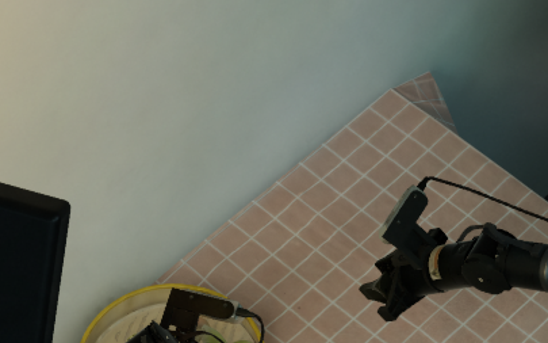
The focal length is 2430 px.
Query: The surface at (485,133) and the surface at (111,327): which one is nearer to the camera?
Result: surface at (111,327)
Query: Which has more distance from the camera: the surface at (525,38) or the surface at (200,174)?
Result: surface at (525,38)
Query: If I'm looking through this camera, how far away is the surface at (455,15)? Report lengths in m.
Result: 3.62
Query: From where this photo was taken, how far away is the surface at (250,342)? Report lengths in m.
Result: 3.27
